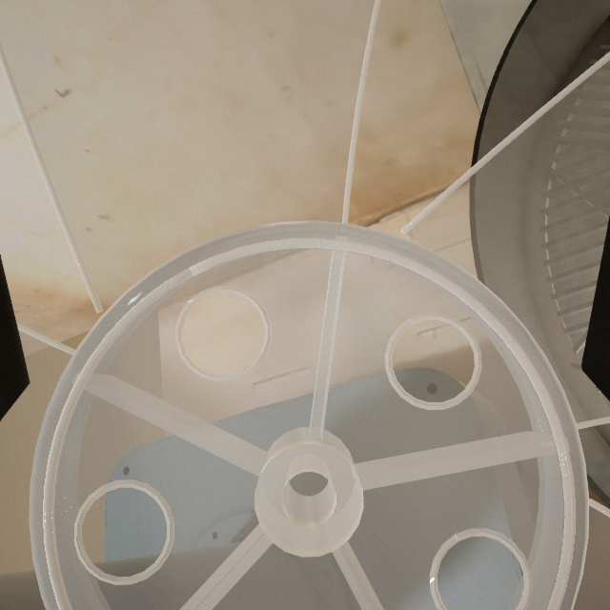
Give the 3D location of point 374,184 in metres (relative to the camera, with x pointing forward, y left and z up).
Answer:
(1.110, -0.128, 0.224)

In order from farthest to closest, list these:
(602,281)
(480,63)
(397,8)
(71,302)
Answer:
(71,302)
(397,8)
(480,63)
(602,281)

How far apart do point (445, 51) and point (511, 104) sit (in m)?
0.61

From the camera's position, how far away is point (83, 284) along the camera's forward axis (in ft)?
4.26

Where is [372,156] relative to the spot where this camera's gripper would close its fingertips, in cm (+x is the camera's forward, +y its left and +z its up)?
(93.9, -11.5, 25.4)

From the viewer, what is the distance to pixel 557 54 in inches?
11.91

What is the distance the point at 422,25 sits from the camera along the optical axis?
0.79 metres

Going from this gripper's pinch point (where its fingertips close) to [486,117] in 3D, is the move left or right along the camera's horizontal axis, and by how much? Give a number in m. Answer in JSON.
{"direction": "right", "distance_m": 0.084}

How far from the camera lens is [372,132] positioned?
97.2 cm

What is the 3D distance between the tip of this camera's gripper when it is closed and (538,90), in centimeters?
26.3

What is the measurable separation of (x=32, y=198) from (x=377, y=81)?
59.4 centimetres

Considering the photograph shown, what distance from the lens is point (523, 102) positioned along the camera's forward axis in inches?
11.71

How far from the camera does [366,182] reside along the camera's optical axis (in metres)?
1.10

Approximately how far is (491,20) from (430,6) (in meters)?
0.42

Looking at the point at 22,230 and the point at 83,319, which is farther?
the point at 83,319

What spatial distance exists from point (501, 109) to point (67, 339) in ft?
4.81

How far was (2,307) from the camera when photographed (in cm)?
8.9

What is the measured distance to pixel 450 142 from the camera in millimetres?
1028

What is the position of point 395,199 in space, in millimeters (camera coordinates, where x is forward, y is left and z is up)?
(1169, -176, 206)

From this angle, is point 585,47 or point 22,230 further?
point 22,230

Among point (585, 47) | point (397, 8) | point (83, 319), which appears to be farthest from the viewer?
point (83, 319)

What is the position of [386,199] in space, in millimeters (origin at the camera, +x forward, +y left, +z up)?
(1164, -158, 205)

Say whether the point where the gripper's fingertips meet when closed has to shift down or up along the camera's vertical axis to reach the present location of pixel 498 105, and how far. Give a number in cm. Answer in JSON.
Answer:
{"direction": "up", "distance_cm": 9.3}

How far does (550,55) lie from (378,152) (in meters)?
0.73

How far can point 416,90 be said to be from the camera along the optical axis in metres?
0.90

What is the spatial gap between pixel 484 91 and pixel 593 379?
1.061ft
